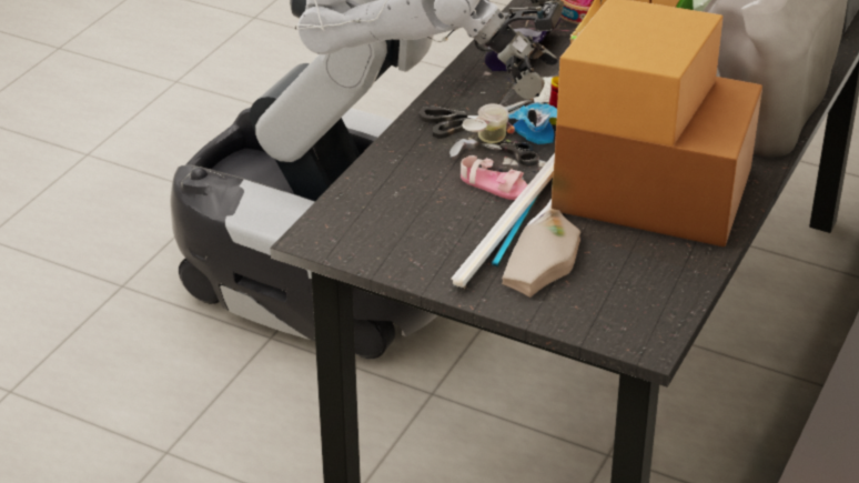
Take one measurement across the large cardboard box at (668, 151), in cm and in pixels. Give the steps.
Actual span ~ 40.3 cm
Edges: (556, 131), (751, 167)
Apparent span = sqrt((751 - 556)**2 + (167 - 131)**2) = 198 px
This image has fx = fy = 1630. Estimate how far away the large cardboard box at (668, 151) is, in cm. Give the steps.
Depth = focal length * actual span / apparent span = 1630 * 40.3 / 198 = 331.8 cm
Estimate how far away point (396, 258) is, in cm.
309.2
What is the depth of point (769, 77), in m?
3.237
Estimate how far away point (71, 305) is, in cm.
414.3
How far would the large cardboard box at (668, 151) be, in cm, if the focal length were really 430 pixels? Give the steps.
Depth = focal length * actual span / apparent span = 430 * 40.3 / 198 = 87.5 cm
